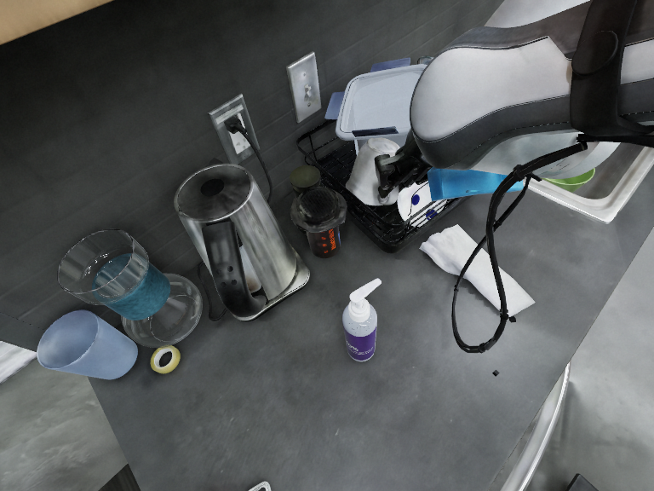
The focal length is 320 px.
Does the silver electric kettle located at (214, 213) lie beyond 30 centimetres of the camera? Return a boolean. true
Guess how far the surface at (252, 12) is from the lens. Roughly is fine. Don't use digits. forty-seven centimetres
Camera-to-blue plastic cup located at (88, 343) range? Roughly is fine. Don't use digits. fifty-five centimetres
